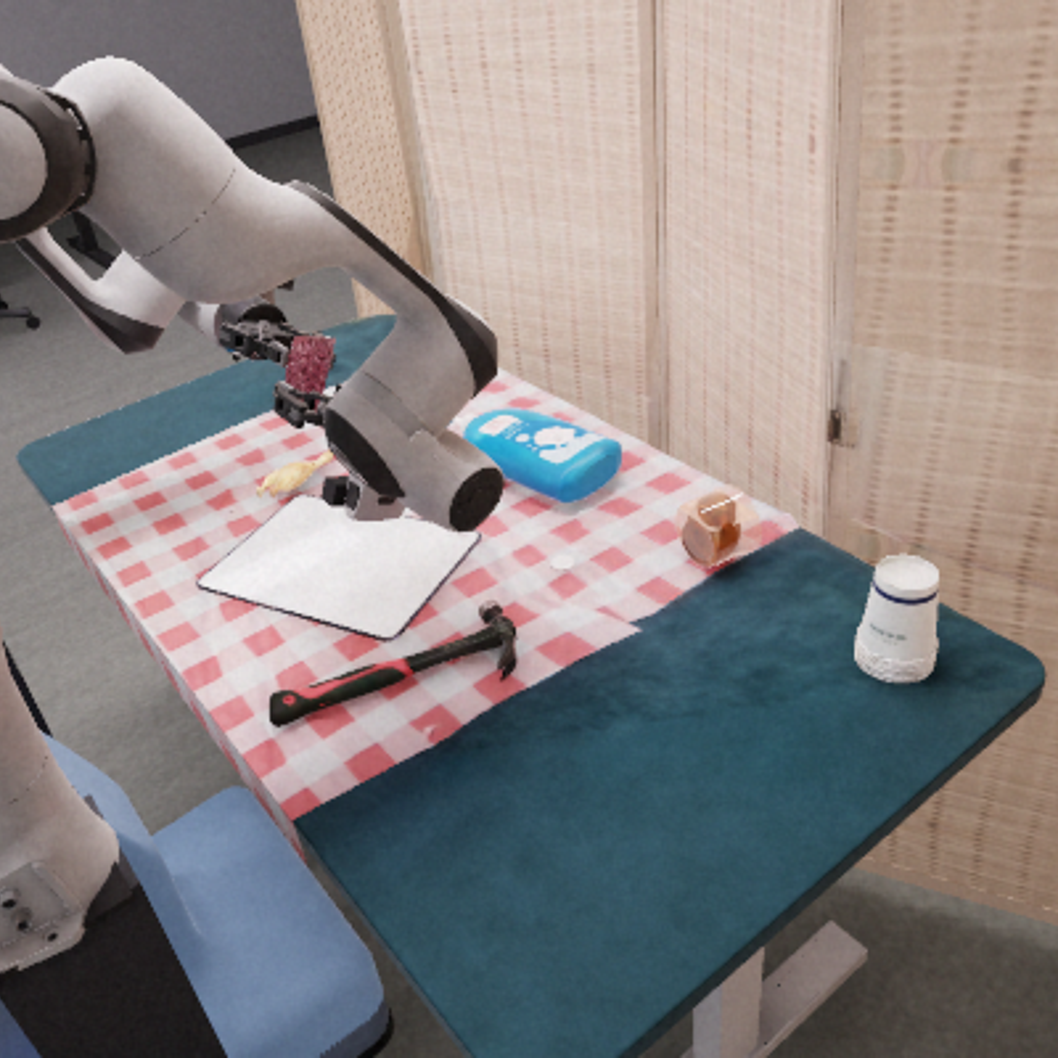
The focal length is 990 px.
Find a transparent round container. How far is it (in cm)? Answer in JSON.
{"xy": [707, 546], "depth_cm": 114.5}
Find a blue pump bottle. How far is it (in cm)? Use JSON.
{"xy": [527, 437], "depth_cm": 135.7}
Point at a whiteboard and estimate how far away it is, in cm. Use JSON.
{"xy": [337, 575], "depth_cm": 124.9}
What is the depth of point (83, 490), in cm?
152.0
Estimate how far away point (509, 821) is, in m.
0.909
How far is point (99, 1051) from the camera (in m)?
0.958
